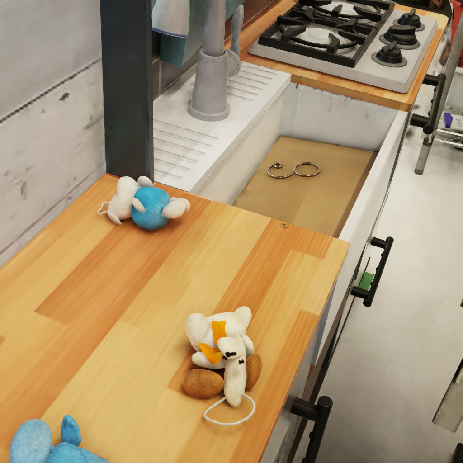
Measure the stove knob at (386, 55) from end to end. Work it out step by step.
Real span ~ 3.2 cm
Edge pixels: (379, 59), (400, 50)
Apparent span = sqrt((400 - 379)**2 + (59 - 50)**2) = 23 px
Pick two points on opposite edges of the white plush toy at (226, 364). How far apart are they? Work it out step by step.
Real span ~ 4.4 cm
Edge pixels: (196, 364), (261, 366)
Apparent span = sqrt((261 - 196)**2 + (366 - 364)**2) = 65 px
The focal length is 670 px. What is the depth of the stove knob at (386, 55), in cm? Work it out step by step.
Depth = focal length * real span / apparent span = 670 * 3.2 / 23 = 93.2 cm
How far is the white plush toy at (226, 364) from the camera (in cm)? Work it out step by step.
Depth = focal length * real span / apparent span = 670 * 4.4 / 65 = 45.4 cm
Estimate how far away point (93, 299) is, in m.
0.52
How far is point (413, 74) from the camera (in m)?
0.92
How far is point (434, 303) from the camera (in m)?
1.43
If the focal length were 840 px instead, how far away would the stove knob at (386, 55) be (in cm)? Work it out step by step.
Depth = focal length * real span / apparent span = 840 * 3.2 / 23 = 116.9 cm
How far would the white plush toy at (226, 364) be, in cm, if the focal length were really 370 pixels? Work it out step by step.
Depth = focal length * real span / apparent span = 370 * 4.4 / 65 = 25.0 cm
